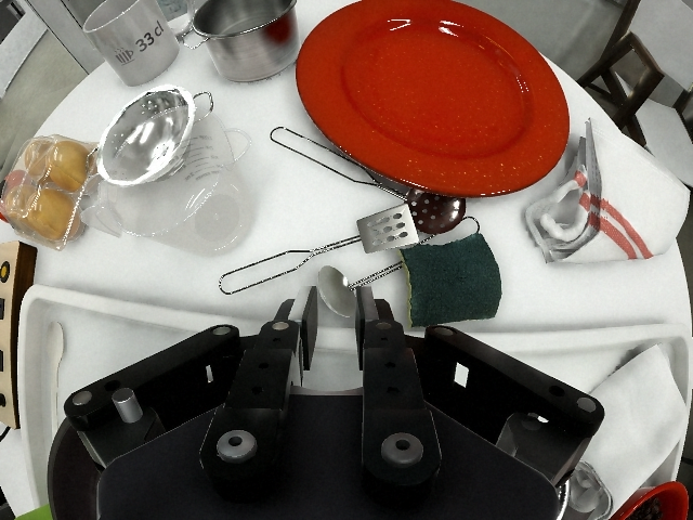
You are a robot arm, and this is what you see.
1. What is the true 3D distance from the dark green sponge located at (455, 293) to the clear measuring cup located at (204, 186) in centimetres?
20.5
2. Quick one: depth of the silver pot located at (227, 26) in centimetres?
25.9
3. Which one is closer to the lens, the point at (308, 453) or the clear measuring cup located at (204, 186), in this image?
point at (308, 453)
